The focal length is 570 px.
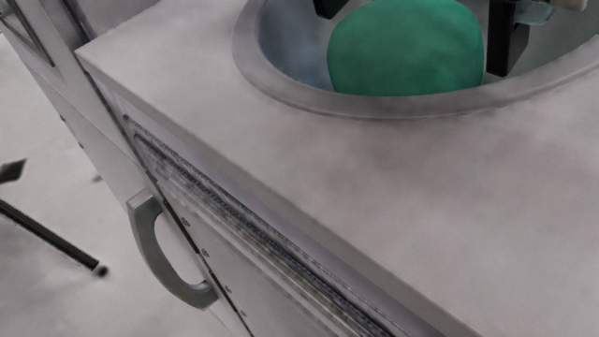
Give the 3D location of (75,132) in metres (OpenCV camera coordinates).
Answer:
(-0.209, -0.034, 0.527)

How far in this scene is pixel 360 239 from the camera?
0.14 m

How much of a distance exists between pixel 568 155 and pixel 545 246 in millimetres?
30

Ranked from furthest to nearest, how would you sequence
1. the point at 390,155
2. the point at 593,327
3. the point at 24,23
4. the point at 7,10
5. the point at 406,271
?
the point at 7,10
the point at 24,23
the point at 390,155
the point at 406,271
the point at 593,327

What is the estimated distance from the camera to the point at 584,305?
0.12 m

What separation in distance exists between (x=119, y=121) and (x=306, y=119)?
0.15 metres

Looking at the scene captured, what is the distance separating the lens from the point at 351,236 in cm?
14.4

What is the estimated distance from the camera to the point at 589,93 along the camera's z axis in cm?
15.9

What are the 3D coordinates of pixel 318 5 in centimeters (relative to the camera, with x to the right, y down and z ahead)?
(0.8, -7.2, 24.8)

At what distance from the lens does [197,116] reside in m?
0.20

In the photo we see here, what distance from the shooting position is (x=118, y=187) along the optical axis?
0.54 metres

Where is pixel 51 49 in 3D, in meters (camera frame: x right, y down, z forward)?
(-0.140, -0.067, 0.319)

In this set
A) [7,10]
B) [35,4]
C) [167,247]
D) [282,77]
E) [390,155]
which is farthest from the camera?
[167,247]

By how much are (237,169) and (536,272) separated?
0.305 feet

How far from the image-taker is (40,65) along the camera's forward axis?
408 millimetres

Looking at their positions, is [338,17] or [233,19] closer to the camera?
[233,19]

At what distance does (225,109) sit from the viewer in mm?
201

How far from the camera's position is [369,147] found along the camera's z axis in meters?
0.17

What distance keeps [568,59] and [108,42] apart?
19.8 cm

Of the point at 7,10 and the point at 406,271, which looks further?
the point at 7,10

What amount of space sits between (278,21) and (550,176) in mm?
156

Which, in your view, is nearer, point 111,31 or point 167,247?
point 111,31

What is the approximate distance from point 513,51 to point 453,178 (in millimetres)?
81
